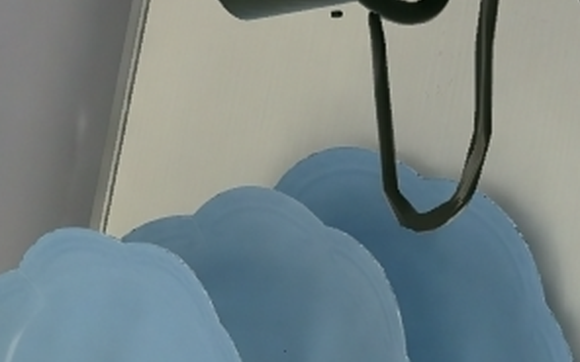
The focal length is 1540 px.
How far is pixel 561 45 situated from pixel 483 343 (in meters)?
0.16

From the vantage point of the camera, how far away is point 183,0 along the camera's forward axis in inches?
36.14

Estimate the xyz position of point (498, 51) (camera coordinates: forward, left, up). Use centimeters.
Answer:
(79.4, -10.8, 6.7)

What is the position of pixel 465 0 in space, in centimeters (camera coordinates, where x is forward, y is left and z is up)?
(80.9, -9.2, 9.5)

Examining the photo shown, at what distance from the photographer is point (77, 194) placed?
0.95 m

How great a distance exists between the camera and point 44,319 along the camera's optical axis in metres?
0.67

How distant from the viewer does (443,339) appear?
0.79 metres

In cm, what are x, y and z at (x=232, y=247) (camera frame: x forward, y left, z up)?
(73.9, 2.7, -3.2)

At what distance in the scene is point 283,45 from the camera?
87.2 cm

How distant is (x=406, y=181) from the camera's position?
0.80m

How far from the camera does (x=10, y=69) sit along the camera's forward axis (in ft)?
2.92

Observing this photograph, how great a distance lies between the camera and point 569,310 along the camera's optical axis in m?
0.75

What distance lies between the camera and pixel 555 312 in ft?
2.48
